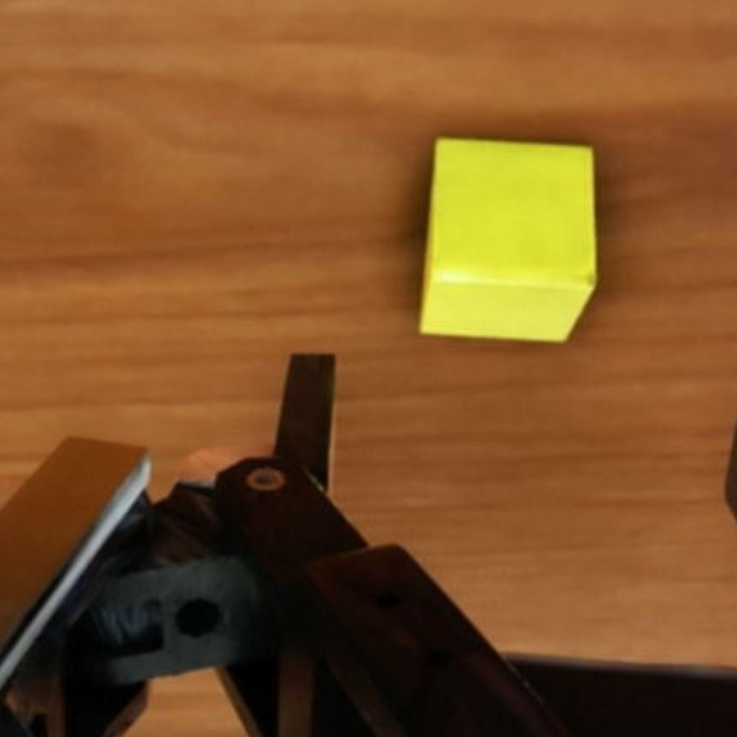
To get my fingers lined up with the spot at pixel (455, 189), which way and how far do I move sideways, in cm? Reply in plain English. To be in line with the spot at pixel (455, 189), the fingertips should slide 1.0 centimetres left.
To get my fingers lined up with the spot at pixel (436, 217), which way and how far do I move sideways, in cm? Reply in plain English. To be in line with the spot at pixel (436, 217), the fingertips should slide 1.4 centimetres left.
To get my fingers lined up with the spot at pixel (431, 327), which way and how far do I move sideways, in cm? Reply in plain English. To be in line with the spot at pixel (431, 327), the fingertips should slide 1.3 centimetres left.
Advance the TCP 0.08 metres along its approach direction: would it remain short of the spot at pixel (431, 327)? no
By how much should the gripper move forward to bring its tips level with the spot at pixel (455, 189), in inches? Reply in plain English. Depth-wise, along the approach, the spot at pixel (455, 189) lies in front of the fingers by 1.3 inches.
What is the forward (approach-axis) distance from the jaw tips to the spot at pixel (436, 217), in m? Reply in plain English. Moving straight along its axis, the tool tip reaches the level of the spot at pixel (436, 217) after 0.029 metres.
